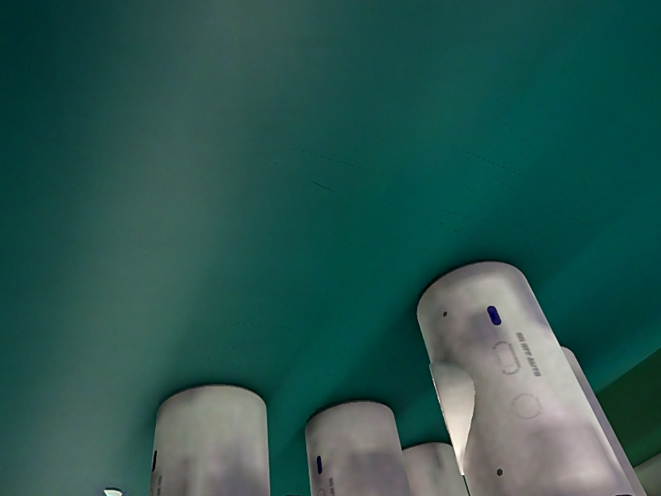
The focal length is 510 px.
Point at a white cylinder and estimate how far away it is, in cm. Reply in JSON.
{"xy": [534, 403], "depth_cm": 15.7}
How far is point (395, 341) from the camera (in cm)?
22.8
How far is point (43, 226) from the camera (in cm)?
14.8
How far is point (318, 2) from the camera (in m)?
0.119
